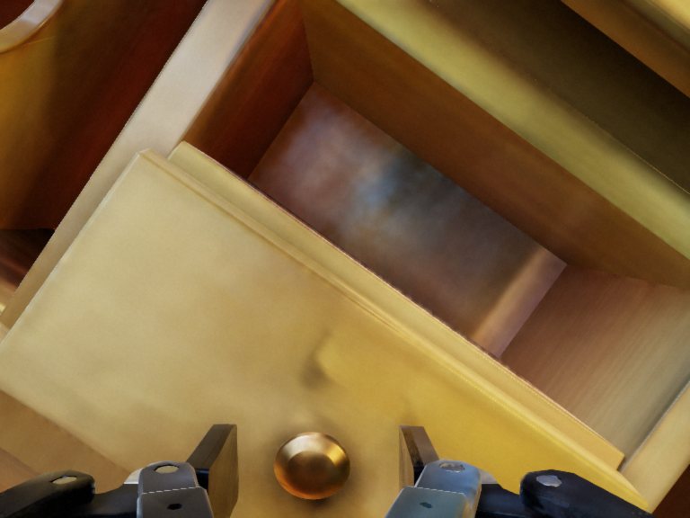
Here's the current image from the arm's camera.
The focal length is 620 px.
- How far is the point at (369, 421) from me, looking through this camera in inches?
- 7.8 in
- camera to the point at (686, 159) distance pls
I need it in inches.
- 8.5 in
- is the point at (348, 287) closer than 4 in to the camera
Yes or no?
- no
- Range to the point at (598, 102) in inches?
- 8.4 in
